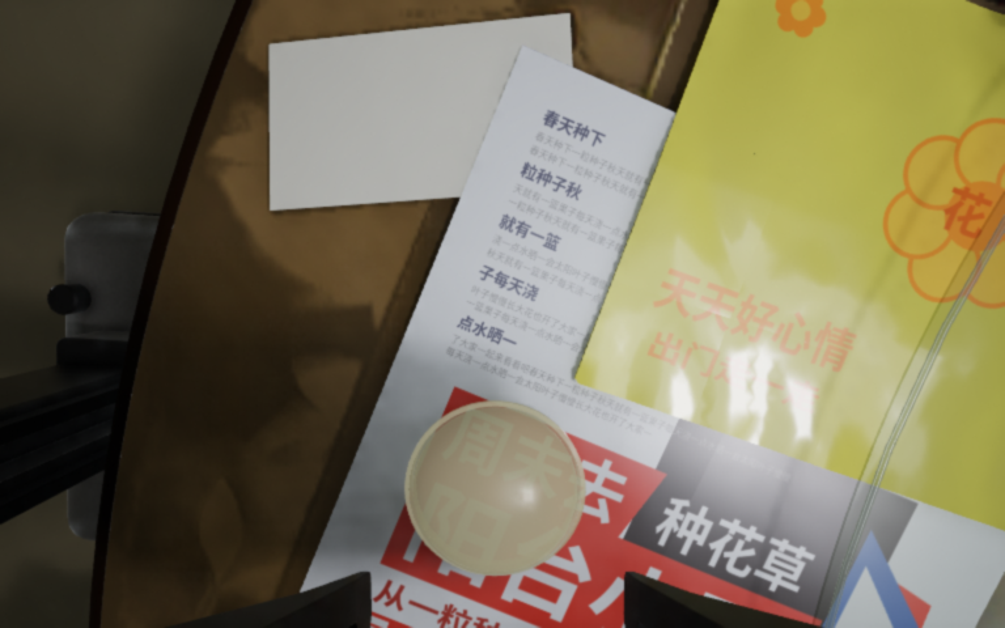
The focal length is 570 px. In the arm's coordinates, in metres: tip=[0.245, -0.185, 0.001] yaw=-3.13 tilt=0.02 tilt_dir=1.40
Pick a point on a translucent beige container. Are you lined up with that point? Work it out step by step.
Translucent beige container: at (509, 509)
Going straight down, the gripper lands at: (498, 562)
Gap right in the image ≈ 0.003 m
Gap up in the image ≈ 0.018 m
Image right, in the arm's axes = (cos(yaw), sin(yaw)) = (cos(-3.13), sin(-3.13)) = (-1.000, -0.012)
Image up, in the arm's axes = (-sin(yaw), cos(yaw)) = (0.012, -1.000)
Move = gap right × image right + gap up × image up = 0.003 × (-1.000, -0.012) + 0.018 × (0.012, -1.000) = (-0.003, -0.018) m
New position = tip + move = (0.245, -0.185) + (-0.003, -0.018) = (0.242, -0.203) m
Length of the move = √((-0.003)² + (-0.018)²) = 0.018 m
Lined up (within 0.02 m)? 0.018 < 0.02, so yes
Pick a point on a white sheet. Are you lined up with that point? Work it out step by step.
White sheet: at (340, 149)
Going straight down, the gripper lands at: (498, 562)
Gap right in the image ≈ -0.049 m
Gap up in the image ≈ 0.125 m
Image right, in the arm's axes = (cos(yaw), sin(yaw)) = (cos(-3.13), sin(-3.13)) = (-1.000, -0.012)
Image up, in the arm's axes = (-sin(yaw), cos(yaw)) = (0.012, -1.000)
Move = gap right × image right + gap up × image up = -0.049 × (-1.000, -0.012) + 0.125 × (0.012, -1.000) = (0.051, -0.124) m
New position = tip + move = (0.245, -0.185) + (0.051, -0.124) = (0.296, -0.309) m
Length of the move = √(0.051² + (-0.124)²) = 0.134 m
Lined up (within 0.02 m)? 0.134 ≥ 0.02, so no
